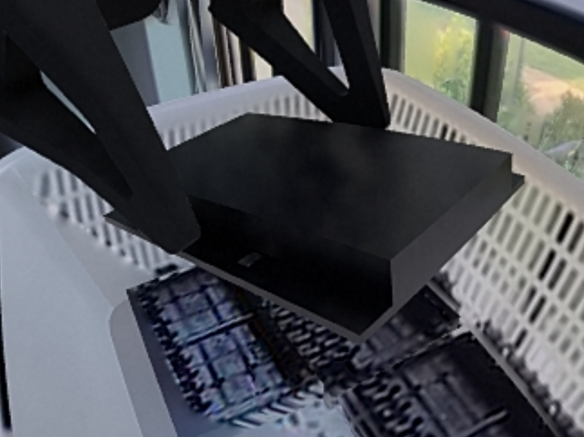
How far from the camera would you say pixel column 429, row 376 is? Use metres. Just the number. 0.272
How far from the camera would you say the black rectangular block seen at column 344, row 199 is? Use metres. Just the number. 0.101
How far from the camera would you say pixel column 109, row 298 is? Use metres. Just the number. 0.338
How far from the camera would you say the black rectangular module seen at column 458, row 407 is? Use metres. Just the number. 0.255
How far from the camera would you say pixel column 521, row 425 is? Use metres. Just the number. 0.243
